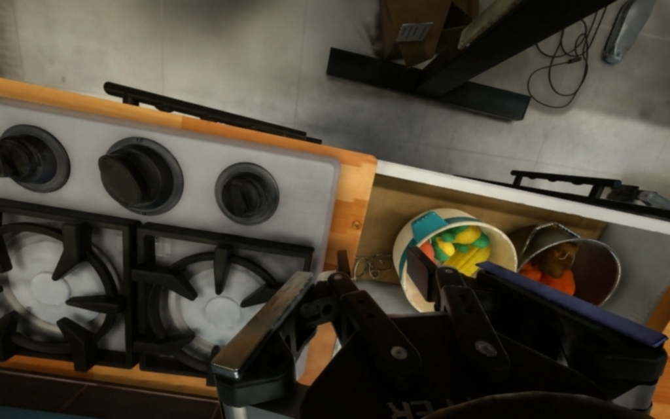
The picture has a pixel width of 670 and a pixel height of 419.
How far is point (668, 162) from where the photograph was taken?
2.530 feet

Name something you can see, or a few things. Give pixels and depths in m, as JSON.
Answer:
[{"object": "brown plush toy", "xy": [563, 258], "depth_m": 0.253}, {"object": "small yellow green plush frog", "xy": [451, 236], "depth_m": 0.268}]

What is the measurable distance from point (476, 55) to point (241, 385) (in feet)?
1.850

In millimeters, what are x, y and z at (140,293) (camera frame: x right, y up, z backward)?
(-160, -69, -190)

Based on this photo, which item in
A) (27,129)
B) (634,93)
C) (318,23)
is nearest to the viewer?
(27,129)

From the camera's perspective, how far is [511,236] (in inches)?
11.86

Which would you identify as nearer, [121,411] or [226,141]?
[226,141]

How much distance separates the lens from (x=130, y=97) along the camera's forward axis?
23.5 cm

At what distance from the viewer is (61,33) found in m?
0.658

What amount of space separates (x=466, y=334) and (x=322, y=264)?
0.477ft

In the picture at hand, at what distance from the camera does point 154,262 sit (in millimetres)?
194

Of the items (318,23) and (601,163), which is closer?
(318,23)

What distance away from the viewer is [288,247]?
187 mm

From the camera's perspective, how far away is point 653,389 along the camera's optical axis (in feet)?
0.227

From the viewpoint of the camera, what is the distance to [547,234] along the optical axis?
0.274 metres

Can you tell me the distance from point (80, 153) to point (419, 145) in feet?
2.470

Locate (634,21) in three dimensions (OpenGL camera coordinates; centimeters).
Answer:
(84.4, 52.9, -65.2)

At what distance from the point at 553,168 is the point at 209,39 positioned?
3.770 feet
